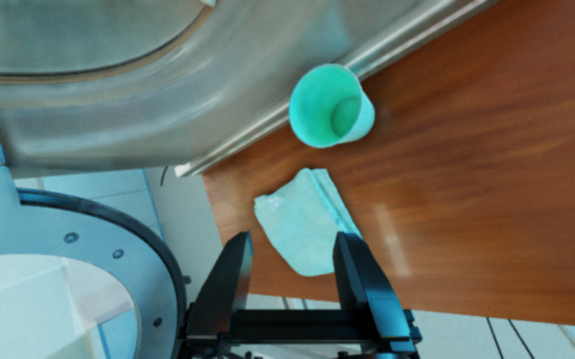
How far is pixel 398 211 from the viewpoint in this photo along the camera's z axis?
164mm

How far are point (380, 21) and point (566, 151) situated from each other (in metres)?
0.13

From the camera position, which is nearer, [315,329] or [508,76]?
[315,329]

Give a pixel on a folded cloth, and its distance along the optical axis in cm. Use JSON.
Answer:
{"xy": [296, 231], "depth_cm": 21.5}

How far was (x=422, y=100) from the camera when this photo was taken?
0.473 ft

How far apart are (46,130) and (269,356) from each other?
11.78 inches

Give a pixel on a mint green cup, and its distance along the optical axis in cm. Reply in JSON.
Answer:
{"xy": [331, 87], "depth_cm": 14.6}

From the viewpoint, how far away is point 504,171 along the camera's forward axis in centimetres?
12.6

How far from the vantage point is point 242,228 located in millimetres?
282

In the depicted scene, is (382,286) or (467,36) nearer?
(382,286)

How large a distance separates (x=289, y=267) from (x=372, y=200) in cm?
13.5

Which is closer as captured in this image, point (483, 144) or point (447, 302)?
point (483, 144)

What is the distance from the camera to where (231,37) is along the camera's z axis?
0.12m

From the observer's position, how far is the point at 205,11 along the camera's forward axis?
0.368ft

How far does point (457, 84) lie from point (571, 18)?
51 millimetres

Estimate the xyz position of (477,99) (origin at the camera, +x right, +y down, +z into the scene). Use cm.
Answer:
(12.5, -5.3, 12.8)

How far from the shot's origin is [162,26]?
12.7 cm

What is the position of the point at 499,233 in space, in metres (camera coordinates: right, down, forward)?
(0.144, 0.037, 0.131)

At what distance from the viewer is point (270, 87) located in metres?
0.14
